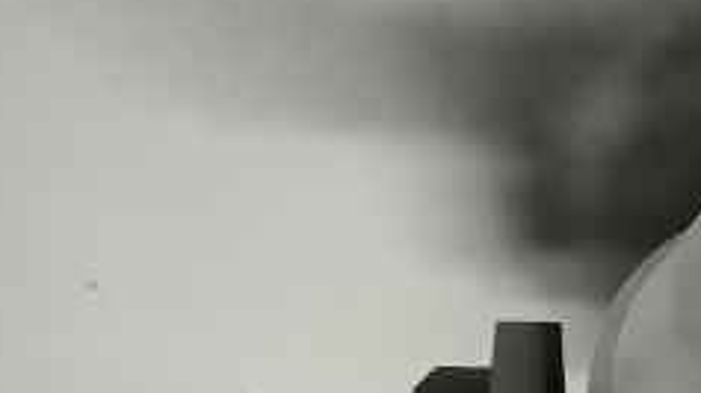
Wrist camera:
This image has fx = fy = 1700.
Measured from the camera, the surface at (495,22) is 13.0 centimeters away.
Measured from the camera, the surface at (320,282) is 17.6 centimeters away.
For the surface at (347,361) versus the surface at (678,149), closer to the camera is the surface at (678,149).
